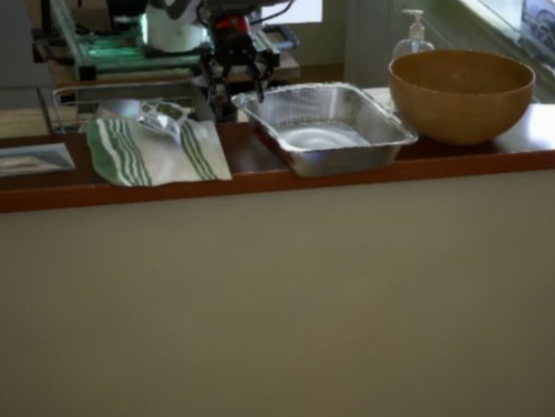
How far off is the snack packet at (157, 112) from whoever took this picture?
A. 2.5 meters
B. 4.3 meters
A
Estimate the distance between the camera and the striped cloth towel at (116, 146).
A. 2.5 meters
B. 1.2 meters
C. 5.2 meters
A
Please tell me the depth of the dishrack at (85, 94) as seen from the camera.
A. 6.1 meters
B. 2.9 meters
B
Give me the depth of the flat rectangular sheet at (23, 164).
A. 4.2 meters
B. 2.4 meters
B
